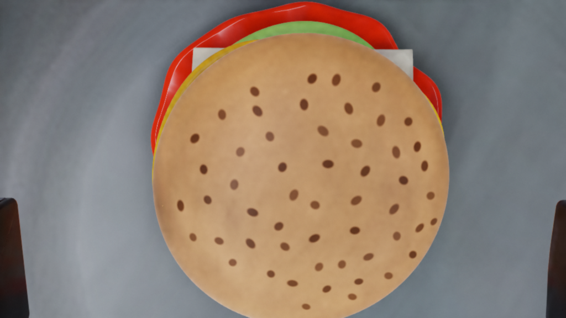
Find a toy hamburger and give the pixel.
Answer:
[336,196]

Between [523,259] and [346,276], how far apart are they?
95 millimetres

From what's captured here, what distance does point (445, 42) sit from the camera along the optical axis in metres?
0.17

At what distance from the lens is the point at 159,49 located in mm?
164

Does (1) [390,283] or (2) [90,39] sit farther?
(2) [90,39]

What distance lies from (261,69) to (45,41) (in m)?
0.08

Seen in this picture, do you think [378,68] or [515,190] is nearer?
[378,68]

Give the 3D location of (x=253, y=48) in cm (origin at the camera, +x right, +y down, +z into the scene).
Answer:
(-0.6, -2.2, 11.4)

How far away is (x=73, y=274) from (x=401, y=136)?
123 mm

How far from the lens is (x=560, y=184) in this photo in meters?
0.18

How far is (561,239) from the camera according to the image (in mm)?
87

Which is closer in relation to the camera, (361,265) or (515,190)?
(361,265)

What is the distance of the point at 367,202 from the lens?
10.9cm

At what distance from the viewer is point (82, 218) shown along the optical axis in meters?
0.18

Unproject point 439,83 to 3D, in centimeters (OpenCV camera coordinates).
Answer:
(4.7, -2.3, 16.8)

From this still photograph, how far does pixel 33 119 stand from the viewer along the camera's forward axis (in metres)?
0.16

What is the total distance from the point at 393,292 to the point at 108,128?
10.5 centimetres

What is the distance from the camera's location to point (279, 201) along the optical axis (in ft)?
0.36
